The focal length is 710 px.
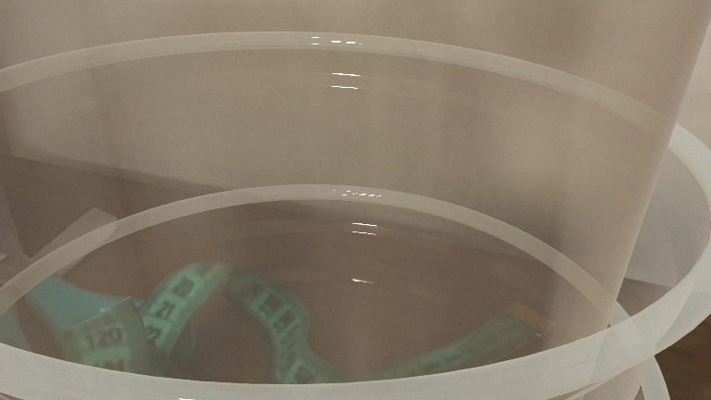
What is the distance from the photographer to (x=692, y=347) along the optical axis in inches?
10.05

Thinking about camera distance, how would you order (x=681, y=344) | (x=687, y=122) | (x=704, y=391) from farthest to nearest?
(x=687, y=122)
(x=681, y=344)
(x=704, y=391)

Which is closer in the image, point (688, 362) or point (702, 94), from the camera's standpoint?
point (688, 362)

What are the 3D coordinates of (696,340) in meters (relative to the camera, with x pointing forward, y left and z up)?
(0.259, -0.125, -0.051)

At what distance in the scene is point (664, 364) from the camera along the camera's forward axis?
0.247 meters

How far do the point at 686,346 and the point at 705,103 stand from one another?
0.093 metres

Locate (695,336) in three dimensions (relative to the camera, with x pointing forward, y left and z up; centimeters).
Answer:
(26.1, -12.5, -5.0)

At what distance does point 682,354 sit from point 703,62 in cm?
10.9

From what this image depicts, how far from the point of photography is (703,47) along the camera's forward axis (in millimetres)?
264

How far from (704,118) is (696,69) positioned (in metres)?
0.020

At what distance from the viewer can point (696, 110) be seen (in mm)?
275

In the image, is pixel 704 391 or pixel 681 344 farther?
pixel 681 344

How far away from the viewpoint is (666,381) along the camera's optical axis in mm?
240

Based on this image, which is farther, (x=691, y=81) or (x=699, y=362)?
(x=691, y=81)

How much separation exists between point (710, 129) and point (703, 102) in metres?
0.011

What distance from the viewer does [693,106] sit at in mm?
274

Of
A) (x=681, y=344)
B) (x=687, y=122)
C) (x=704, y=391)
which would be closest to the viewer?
(x=704, y=391)

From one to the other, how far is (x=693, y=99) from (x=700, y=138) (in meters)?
0.016

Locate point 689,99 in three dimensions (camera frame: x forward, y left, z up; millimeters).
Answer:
(274, -129, 39)

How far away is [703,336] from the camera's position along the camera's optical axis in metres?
0.261

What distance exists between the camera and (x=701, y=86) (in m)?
0.270

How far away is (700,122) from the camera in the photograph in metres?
0.276
